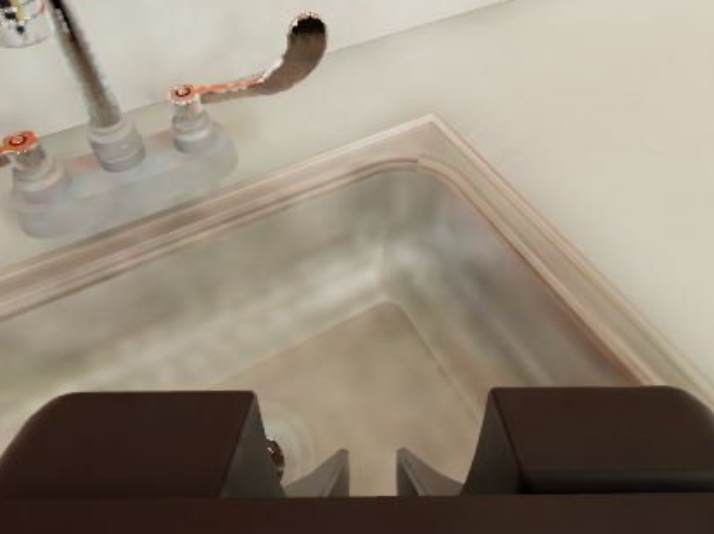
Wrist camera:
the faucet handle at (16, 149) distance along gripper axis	20.4 cm.
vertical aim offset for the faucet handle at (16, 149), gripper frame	Up: 1.9 cm.
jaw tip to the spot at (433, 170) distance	28.1 cm.
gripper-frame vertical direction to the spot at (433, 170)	Down.
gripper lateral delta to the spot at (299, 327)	Left: 5.9 cm.
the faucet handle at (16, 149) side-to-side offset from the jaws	Left: 21.5 cm.
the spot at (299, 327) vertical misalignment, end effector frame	Down: 15.3 cm.
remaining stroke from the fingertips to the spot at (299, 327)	25.1 cm.
